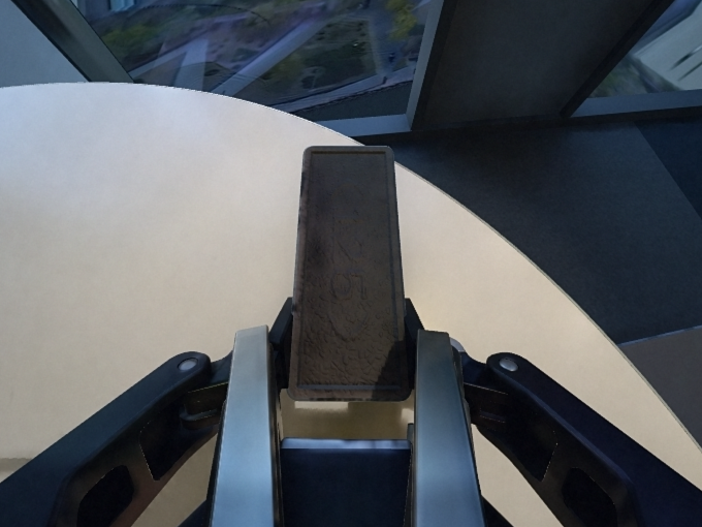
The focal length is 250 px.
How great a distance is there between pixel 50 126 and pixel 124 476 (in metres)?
0.299

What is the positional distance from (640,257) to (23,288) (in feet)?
6.957

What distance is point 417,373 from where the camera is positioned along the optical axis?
62 millimetres

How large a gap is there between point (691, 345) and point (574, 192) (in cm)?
153.7

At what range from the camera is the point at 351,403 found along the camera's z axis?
5.37 inches

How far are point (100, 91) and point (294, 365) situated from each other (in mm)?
307

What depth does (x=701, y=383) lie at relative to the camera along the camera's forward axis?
0.326 meters

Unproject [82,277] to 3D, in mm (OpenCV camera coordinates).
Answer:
(-174, 9, 164)

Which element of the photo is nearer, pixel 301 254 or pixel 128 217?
pixel 301 254

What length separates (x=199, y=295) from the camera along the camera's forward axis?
0.159m

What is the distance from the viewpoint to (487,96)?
1.466m

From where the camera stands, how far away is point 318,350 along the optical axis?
4.08 inches

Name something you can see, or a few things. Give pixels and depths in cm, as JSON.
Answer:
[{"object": "dark rectangular slab", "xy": [368, 349], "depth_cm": 10.4}]

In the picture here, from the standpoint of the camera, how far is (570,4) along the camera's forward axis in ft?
3.629

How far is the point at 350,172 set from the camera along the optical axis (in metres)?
0.134

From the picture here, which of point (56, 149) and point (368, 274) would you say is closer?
point (368, 274)

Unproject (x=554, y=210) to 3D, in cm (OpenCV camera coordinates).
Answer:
(117.3, -30.6, 145.7)

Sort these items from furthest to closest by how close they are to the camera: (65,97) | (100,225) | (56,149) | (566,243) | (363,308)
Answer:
(566,243) → (65,97) → (56,149) → (100,225) → (363,308)
